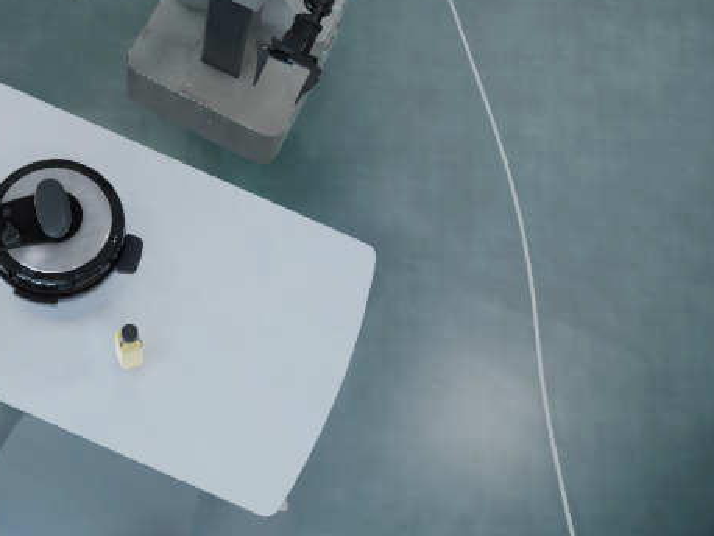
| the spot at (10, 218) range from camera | 1.65 metres. |
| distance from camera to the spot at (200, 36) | 2.72 metres. |
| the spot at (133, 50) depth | 2.66 metres. |
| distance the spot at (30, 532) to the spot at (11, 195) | 0.78 metres. |
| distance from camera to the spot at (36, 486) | 2.04 metres. |
